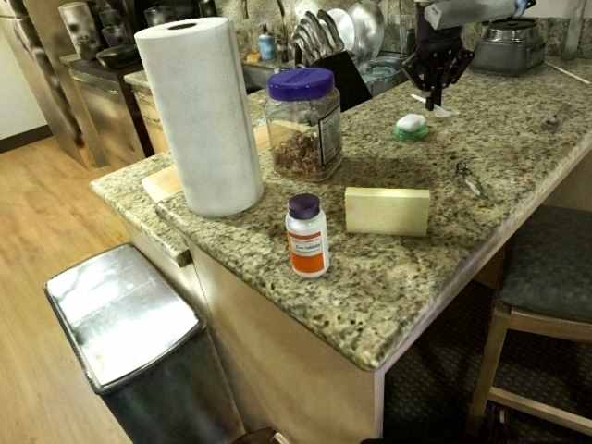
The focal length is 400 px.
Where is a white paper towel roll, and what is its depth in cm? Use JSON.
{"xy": [228, 162], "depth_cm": 61.6}
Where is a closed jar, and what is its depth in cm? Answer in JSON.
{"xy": [300, 135], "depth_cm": 67.4}
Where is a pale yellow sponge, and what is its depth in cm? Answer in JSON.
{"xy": [369, 213], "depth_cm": 56.0}
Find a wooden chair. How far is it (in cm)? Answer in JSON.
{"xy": [550, 260], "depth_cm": 95.4}
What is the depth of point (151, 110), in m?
2.11
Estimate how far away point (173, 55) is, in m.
0.52
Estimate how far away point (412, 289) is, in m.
0.48
